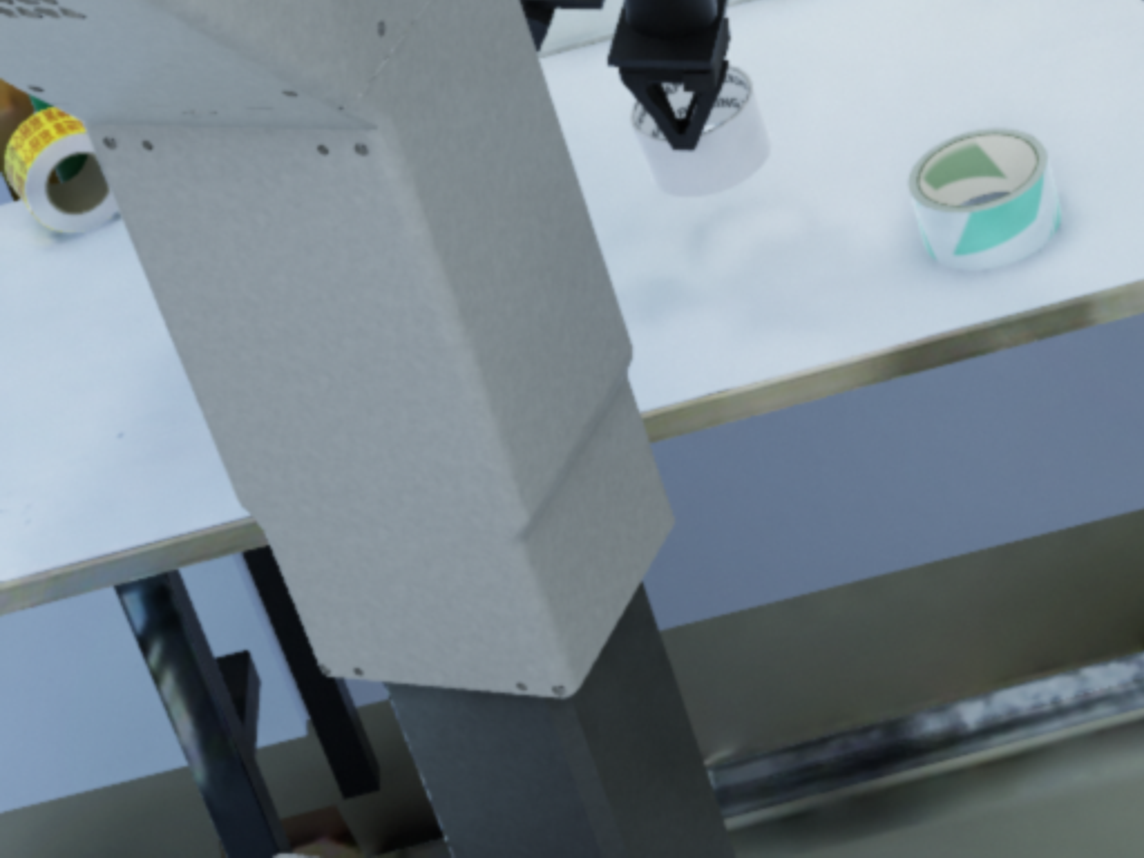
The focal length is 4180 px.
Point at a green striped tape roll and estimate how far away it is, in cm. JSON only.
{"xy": [986, 244], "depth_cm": 265.7}
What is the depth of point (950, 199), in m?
2.727
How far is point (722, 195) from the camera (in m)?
2.813
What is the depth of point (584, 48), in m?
3.007
